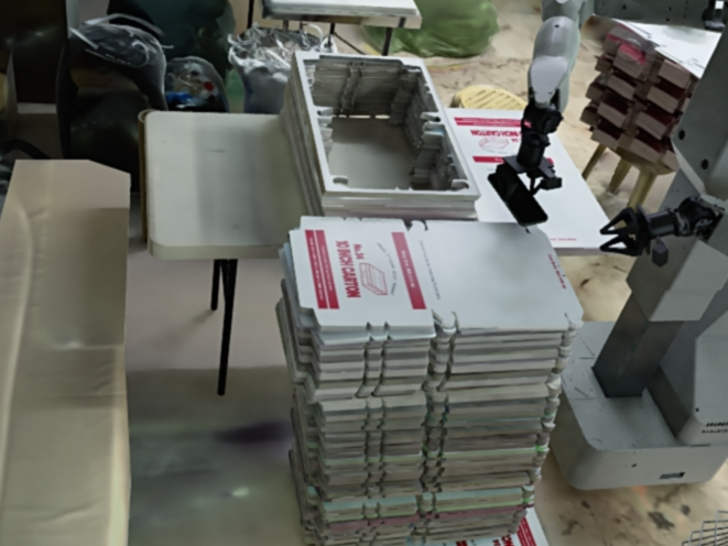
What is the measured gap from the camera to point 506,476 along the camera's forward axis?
2.238 meters

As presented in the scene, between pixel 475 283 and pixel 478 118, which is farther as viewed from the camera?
pixel 478 118

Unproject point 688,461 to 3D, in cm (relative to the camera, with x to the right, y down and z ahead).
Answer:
(94.5, 54.9, 254.7)

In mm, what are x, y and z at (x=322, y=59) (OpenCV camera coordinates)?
(-119, -607, 2458)

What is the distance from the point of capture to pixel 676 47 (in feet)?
9.946

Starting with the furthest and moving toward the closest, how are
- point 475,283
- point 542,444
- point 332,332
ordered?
1. point 542,444
2. point 475,283
3. point 332,332

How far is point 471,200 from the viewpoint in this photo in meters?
2.089

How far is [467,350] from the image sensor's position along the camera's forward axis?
73.29 inches

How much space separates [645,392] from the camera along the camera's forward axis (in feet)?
8.616

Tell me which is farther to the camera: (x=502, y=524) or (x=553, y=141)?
(x=553, y=141)

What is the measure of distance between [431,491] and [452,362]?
1.597 feet

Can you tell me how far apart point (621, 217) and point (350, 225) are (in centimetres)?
60.3

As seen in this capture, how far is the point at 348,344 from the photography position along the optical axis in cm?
175.1

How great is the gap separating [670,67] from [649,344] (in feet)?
3.477

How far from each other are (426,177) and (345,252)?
0.580 metres

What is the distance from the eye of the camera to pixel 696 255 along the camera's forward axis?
216.9 cm

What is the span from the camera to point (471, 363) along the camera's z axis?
1.892m
